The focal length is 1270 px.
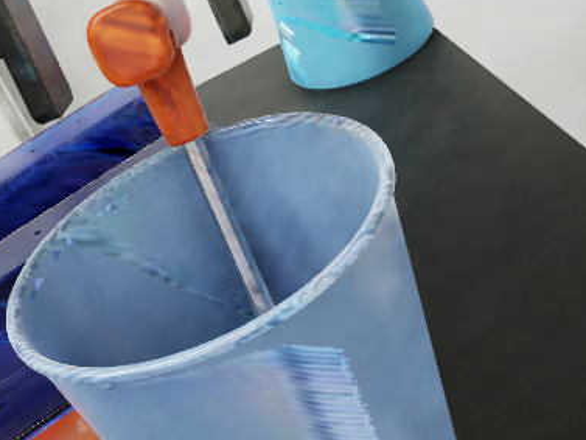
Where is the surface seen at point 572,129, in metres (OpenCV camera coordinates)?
(0.393, -0.127, 1.802)

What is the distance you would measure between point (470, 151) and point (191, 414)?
293 mm

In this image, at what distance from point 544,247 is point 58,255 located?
20.8 centimetres

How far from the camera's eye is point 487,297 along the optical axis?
44.1 cm

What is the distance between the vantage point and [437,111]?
0.558m

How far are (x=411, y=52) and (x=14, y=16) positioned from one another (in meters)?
0.345

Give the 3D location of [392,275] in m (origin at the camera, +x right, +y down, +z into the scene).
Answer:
(0.020, 0.012, 0.264)

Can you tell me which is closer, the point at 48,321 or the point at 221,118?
the point at 48,321

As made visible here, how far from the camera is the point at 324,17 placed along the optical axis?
1.951ft

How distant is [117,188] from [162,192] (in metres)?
0.012

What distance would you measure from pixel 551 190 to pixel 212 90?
0.245 m

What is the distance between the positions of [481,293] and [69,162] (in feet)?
0.534

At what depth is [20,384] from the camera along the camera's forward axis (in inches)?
17.43

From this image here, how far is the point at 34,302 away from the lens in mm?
289

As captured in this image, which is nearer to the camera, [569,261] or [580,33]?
[569,261]

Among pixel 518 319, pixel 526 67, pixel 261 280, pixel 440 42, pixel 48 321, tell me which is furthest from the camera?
pixel 526 67

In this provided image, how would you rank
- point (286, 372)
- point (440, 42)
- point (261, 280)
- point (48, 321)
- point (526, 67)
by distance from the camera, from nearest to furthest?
point (286, 372), point (48, 321), point (261, 280), point (440, 42), point (526, 67)

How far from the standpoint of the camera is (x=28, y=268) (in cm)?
29.2

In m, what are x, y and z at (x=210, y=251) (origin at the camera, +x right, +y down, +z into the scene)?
(-0.021, 0.008, 0.325)

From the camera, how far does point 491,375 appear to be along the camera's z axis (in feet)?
1.340

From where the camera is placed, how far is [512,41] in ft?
5.617

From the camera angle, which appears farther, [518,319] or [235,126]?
[518,319]

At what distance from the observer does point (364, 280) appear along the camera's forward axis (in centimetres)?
25.4
